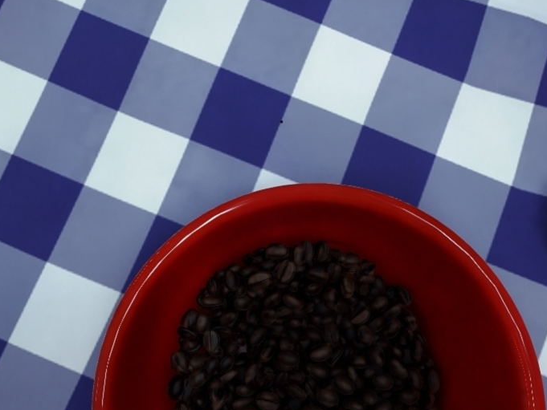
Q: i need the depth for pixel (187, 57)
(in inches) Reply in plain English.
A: The range from the camera to pixel (187, 57) is 9.0 in.
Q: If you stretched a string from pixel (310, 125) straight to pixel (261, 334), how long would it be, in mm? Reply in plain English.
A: In the real scene, pixel (310, 125) and pixel (261, 334) are separated by 108 mm, point to point.
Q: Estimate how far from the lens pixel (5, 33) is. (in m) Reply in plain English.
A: Measured from the camera, pixel (5, 33) is 0.229 m away.
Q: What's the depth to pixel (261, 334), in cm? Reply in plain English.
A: Pixel (261, 334) has a depth from the camera of 18.9 cm.
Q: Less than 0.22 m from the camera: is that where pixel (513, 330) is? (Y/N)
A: Y.
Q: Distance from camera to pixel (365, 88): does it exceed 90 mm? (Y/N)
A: Y.
